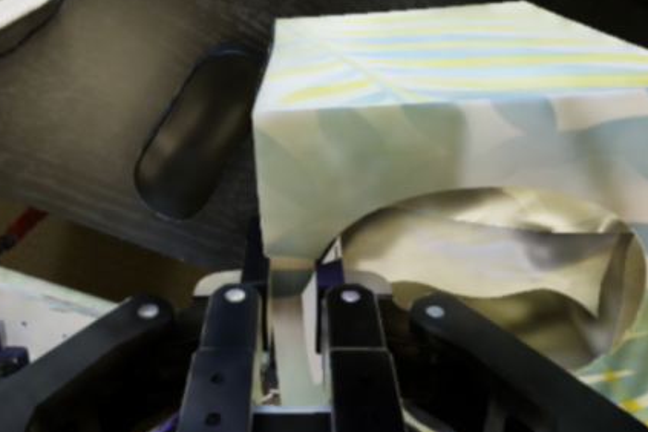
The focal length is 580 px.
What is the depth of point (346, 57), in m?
0.185
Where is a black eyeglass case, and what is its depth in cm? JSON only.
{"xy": [204, 111], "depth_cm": 46.9}
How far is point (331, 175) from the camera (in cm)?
14.2
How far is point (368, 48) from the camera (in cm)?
19.5
